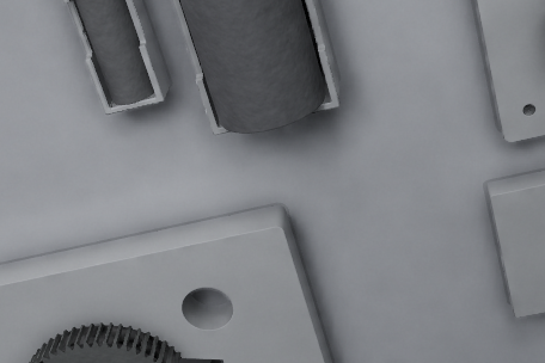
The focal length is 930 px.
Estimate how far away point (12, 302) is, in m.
0.308
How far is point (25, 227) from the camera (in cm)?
31.2
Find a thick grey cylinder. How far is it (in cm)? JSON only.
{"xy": [221, 8], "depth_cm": 24.5}
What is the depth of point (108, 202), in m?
0.307
